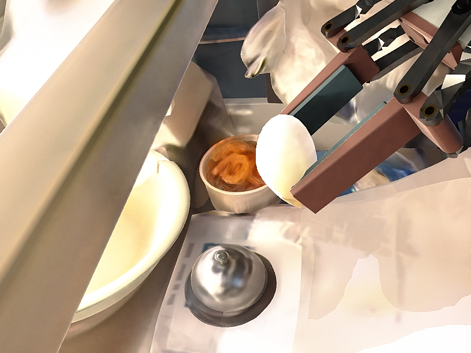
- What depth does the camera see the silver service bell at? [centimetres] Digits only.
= 42.1
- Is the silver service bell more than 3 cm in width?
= yes
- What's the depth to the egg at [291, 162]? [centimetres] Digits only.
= 23.1
